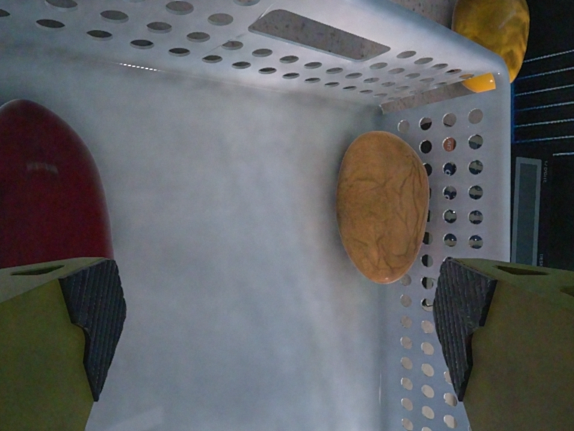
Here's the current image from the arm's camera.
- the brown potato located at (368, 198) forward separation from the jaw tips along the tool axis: 14.4 cm
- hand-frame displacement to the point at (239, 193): left by 2.2 cm, down by 3.6 cm and forward by 12.5 cm
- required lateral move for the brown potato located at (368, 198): right
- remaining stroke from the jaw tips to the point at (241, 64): 15.7 cm
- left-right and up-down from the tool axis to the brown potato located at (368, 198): right by 4.8 cm and down by 4.8 cm
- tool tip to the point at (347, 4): 10.2 cm
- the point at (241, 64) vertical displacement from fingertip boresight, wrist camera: up by 2.2 cm
